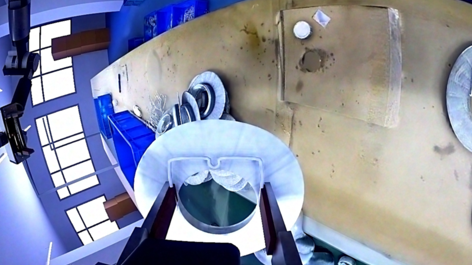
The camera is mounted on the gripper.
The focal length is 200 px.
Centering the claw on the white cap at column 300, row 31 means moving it 10.5 centimetres to the right and 13.3 centimetres up.
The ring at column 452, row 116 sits 11.7 centimetres from the camera.
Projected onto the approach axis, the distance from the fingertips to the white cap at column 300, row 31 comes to 17.4 centimetres.
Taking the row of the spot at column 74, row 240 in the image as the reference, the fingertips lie above it.
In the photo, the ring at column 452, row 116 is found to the right of the gripper.
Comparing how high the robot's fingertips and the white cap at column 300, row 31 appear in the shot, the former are lower.
